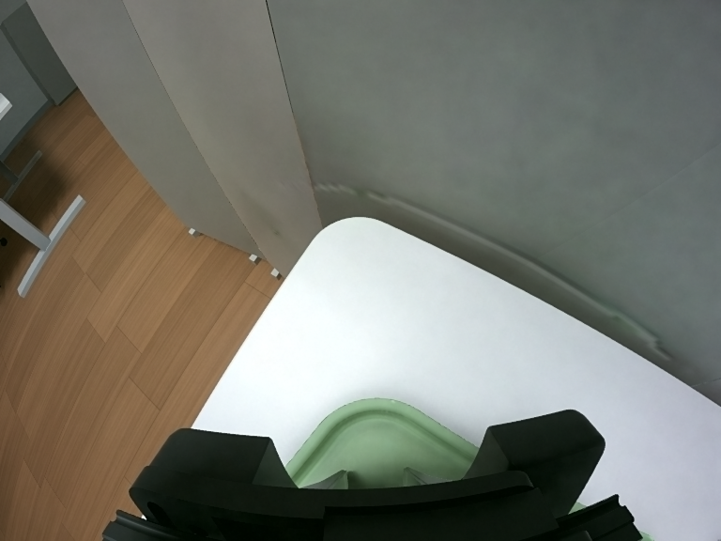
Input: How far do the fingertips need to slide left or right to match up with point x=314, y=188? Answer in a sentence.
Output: To line the gripper up with point x=314, y=188, it needs to move 0.047 m to the left.
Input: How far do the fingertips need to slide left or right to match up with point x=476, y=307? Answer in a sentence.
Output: To line the gripper up with point x=476, y=307, it needs to move 0.061 m to the right.
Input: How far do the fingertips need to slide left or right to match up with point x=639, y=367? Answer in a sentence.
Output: To line the gripper up with point x=639, y=367, it needs to move 0.184 m to the right.
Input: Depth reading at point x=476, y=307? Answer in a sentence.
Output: From the viewpoint of this photo, point x=476, y=307 is 0.178 m away.
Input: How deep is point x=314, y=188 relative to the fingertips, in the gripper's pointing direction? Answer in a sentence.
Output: The axial distance from the jaws to point x=314, y=188 is 0.168 m.
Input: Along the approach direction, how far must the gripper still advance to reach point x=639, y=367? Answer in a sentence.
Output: The axial distance from the jaws to point x=639, y=367 is 0.025 m.
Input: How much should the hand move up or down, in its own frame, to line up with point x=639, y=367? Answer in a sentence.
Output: Relative to where the jaws point in the wrist view, point x=639, y=367 is 0.029 m up.
